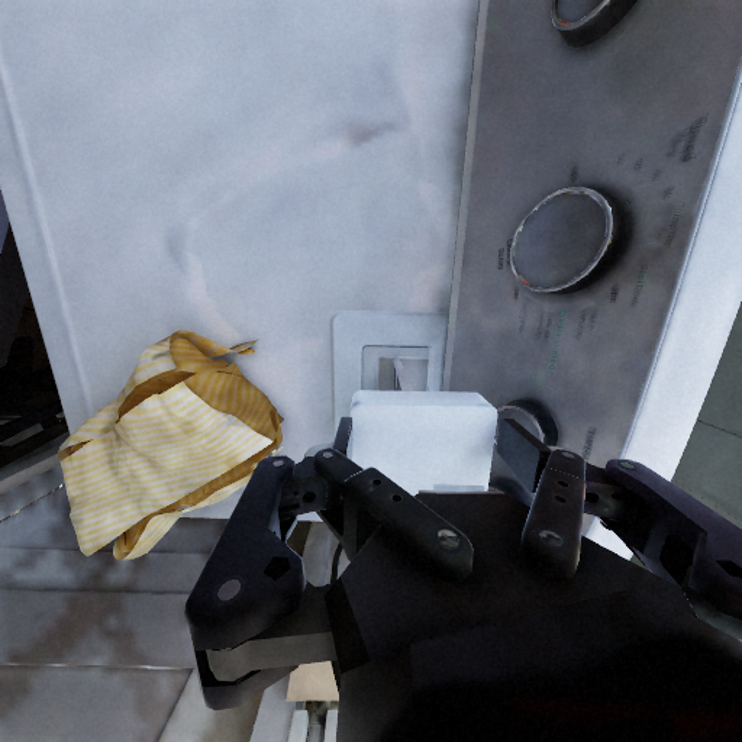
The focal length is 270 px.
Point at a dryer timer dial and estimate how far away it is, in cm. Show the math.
Location: (583, 239)
Edge pixels: (534, 206), (604, 275)
Size in pixels = sqrt((604 - 534)**2 + (275 - 206)**2) = 98 px
True size ~ 7.0 cm
Depth = focal length * true size / size in pixels = 270 * 7.0 / 98 = 19.3 cm
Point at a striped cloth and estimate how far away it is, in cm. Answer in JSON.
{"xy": [180, 425], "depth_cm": 27.0}
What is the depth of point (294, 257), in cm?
31.3
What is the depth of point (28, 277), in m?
0.319
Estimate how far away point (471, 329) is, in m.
0.288
